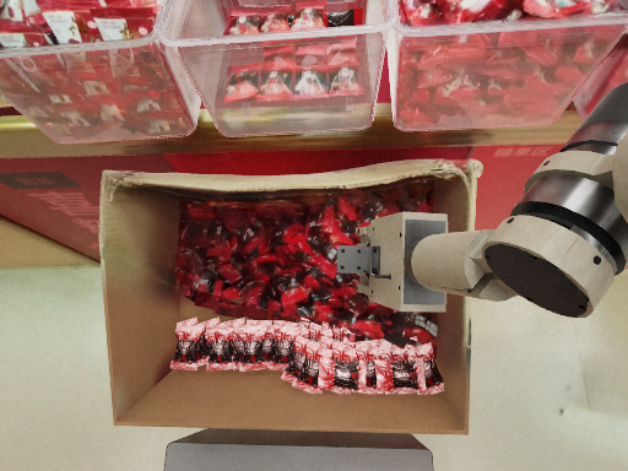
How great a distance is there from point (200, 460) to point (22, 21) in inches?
28.69

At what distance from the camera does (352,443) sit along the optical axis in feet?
2.56

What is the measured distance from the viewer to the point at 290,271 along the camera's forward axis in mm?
604

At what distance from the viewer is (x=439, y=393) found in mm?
533

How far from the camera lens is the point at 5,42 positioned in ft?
1.14

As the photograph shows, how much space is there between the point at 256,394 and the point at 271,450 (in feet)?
0.92

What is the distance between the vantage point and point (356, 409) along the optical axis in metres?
0.50

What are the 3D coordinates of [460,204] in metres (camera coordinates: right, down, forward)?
(0.165, -0.035, 0.455)

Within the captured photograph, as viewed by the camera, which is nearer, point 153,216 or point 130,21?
point 130,21

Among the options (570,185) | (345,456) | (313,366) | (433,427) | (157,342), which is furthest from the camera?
(345,456)

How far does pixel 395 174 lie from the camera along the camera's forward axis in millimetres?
444

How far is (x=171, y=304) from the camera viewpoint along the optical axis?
2.037 ft

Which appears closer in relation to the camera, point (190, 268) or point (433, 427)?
point (433, 427)

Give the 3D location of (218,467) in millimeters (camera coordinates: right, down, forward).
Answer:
(-176, 430, 748)

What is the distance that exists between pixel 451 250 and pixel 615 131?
10.2 cm

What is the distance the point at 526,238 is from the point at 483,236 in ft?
0.17

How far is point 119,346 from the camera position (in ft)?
1.60
